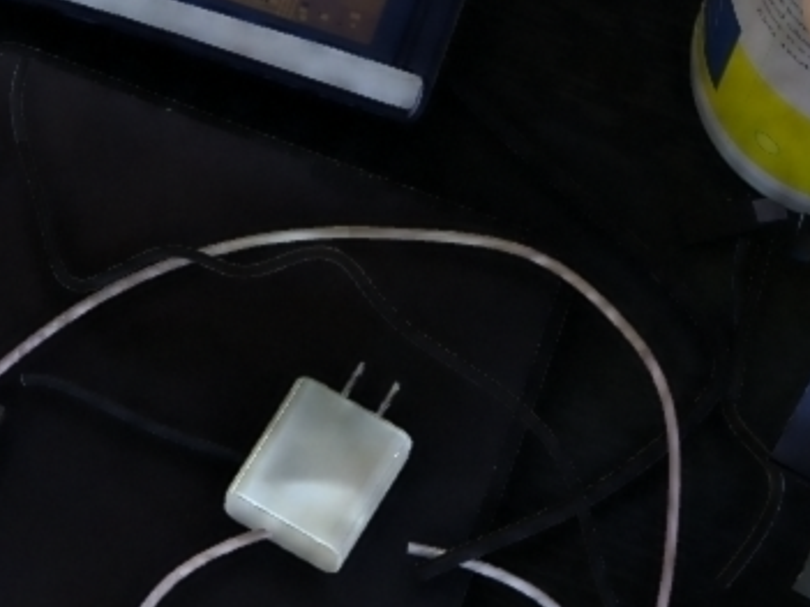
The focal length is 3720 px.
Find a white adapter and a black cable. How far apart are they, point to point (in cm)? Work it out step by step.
White adapter: pixel (342, 467), depth: about 113.9 cm
Black cable: pixel (109, 275), depth: about 115.4 cm
Offset across the image: about 9.4 cm
Depth offset = 115.4 - 113.9 = 1.5 cm
Distance = sqrt(offset across the image^2 + depth offset^2) = sqrt(9.4^2 + 1.5^2) = 9.5 cm
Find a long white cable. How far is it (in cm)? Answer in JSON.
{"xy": [321, 231], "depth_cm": 118.2}
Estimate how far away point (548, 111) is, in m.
1.215
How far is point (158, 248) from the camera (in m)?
1.155
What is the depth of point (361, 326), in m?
1.178
